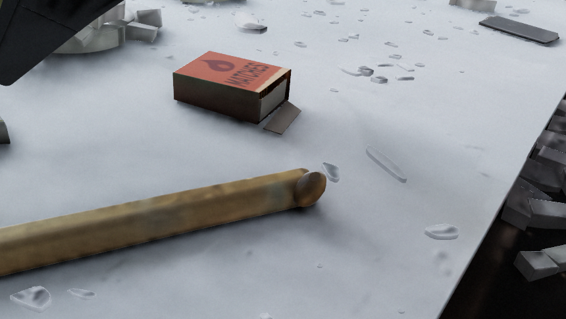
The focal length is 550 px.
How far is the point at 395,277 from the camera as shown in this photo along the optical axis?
203mm

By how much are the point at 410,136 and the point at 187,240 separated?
5.78 inches

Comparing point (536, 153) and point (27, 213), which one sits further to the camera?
point (536, 153)

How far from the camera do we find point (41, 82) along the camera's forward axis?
0.303 meters

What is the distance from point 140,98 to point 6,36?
0.338 ft

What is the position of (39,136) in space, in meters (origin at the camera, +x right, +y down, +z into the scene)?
(-0.116, -0.011, 0.256)

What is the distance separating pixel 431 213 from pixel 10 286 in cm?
16.9

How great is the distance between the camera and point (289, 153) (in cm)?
27.0

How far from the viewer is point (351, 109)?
1.051ft

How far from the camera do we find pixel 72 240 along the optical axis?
0.185 m

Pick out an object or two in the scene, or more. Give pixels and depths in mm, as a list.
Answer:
- orange matchbox [268,91]: 317 mm
- chip [382,160]: 268 mm

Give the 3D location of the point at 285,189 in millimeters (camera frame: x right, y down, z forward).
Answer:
(1, 12, 224)

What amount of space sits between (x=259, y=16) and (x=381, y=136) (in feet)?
0.649

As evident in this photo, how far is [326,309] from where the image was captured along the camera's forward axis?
18.6 cm

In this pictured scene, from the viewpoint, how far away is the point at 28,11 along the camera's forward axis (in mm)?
201

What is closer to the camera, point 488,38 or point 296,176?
point 296,176

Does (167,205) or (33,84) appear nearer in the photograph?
(167,205)

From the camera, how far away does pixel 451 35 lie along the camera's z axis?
18.19 inches
